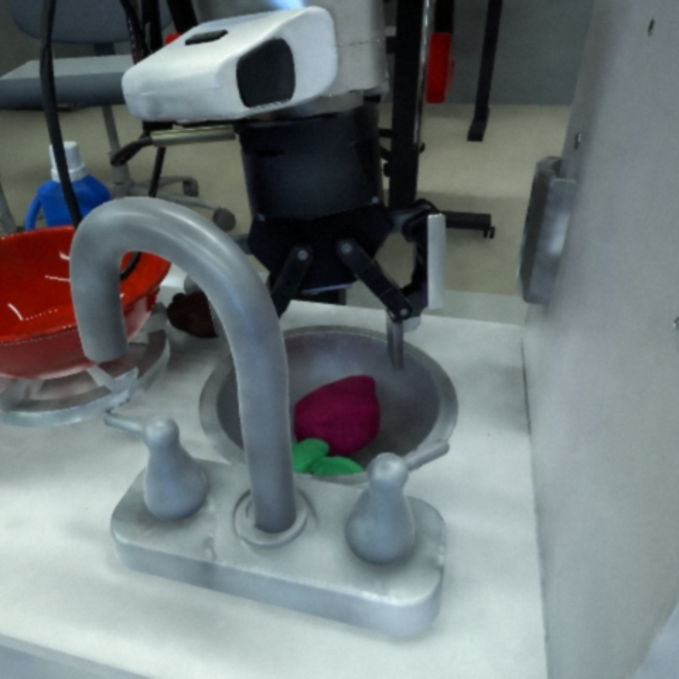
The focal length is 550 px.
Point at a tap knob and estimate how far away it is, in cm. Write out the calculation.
Pixel: (385, 539)
Edges: (367, 562), (409, 454)
Apparent size = √((409 - 367)² + (562 - 454)²) = 116 px
True size ≈ 4.9 cm
Distance = focal length · true size / apparent size = 550 · 4.9 / 116 = 23.2 cm
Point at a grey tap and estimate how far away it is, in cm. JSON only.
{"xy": [239, 303], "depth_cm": 18.3}
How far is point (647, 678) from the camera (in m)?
0.138
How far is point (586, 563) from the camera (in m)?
0.189
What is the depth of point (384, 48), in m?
0.260
